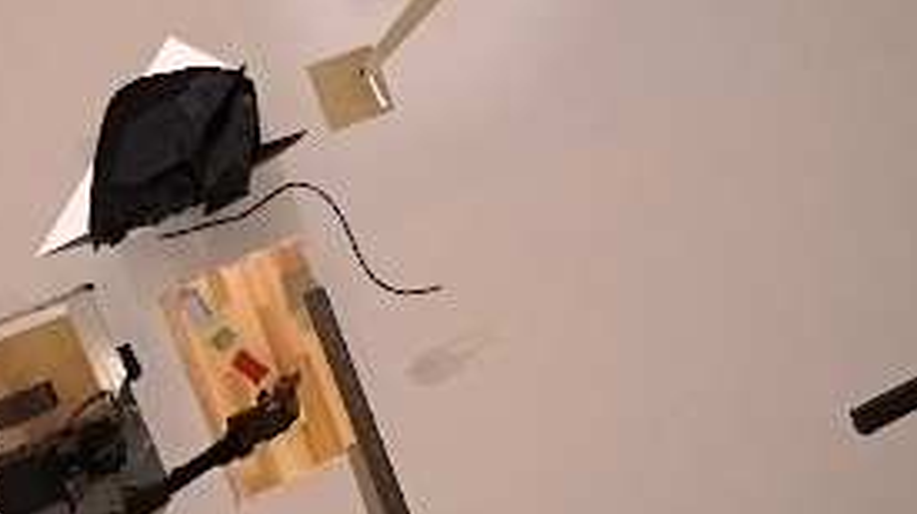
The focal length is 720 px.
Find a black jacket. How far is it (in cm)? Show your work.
Position in the image: (148, 171)
Opposite edges: (160, 73), (206, 216)
Size in pixels = sqrt((206 - 160)**2 + (216 - 73)**2) = 150 px
True size ~ 27.3 cm
Distance = focal length * true size / size in pixels = 720 * 27.3 / 150 = 131.0 cm
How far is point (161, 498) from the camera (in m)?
0.879
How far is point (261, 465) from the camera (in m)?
1.275
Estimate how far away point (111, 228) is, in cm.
124.7
